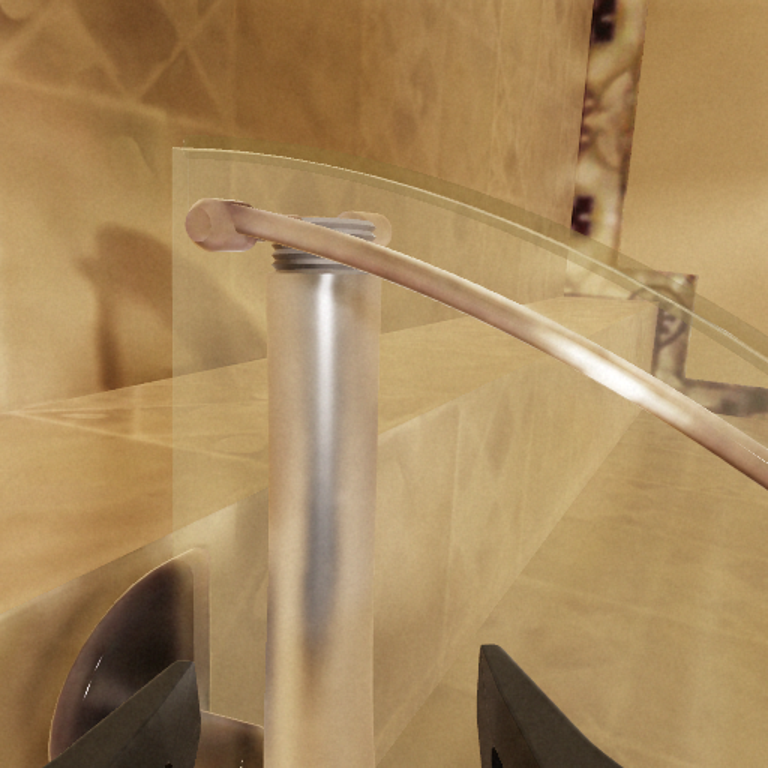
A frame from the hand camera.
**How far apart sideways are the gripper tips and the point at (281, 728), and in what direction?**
Left: 1.2 cm.

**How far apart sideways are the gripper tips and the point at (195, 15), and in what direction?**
Left: 9.2 cm.

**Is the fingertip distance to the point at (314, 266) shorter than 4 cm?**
No.

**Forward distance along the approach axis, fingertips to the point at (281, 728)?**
1.5 cm.

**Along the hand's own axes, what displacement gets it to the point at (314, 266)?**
Left: 0.5 cm, up: 6.1 cm, forward: 3.5 cm.

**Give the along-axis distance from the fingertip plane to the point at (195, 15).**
32.8 cm.

